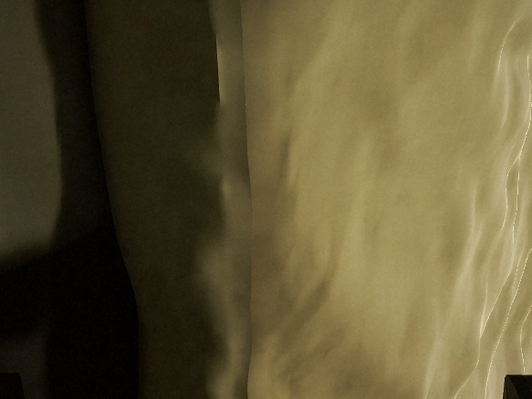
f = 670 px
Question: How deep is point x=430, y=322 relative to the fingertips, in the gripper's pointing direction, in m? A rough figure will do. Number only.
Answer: 0.03

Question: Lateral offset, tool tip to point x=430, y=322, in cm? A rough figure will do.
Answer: 4 to the right

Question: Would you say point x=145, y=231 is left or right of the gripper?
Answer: left

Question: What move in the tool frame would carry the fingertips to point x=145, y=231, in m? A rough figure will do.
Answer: 0.02 to the left, 0.03 up, 0.01 forward

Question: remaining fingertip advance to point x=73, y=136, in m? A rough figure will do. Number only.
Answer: 0.01

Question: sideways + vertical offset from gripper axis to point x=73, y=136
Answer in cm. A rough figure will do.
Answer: 4 to the left, 5 up

